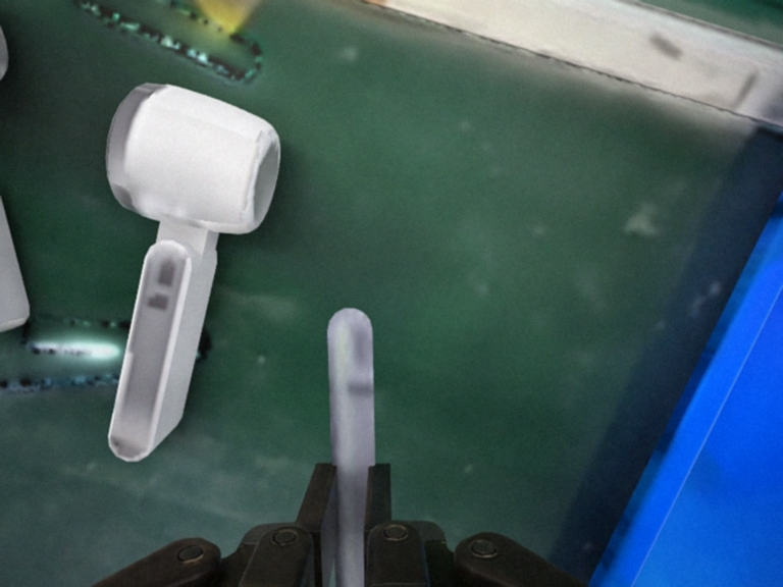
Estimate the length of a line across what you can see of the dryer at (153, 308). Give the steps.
True size: about 16.6 cm
Edges: (117, 456), (207, 96)
Size in pixels = sqrt((207 - 117)^2 + (456 - 96)^2) = 371 px
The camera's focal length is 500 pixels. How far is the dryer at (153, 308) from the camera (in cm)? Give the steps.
Depth = focal length * true size / size in pixels = 500 * 16.6 / 371 = 22.4 cm
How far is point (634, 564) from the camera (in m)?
0.232
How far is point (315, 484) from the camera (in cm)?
13.7
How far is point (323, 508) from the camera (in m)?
0.125
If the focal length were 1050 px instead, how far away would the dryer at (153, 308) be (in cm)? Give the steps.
Depth = focal length * true size / size in pixels = 1050 * 16.6 / 371 = 47.0 cm
